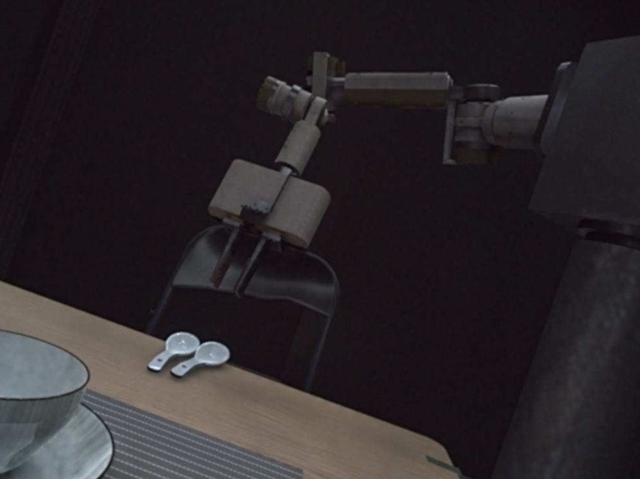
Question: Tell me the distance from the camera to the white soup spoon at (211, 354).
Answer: 0.741 m

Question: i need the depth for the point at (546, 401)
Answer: 0.699 m

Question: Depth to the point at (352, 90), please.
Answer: 1.097 m

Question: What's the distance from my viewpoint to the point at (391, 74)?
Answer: 1.066 m

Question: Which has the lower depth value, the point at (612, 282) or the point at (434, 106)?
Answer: the point at (612, 282)

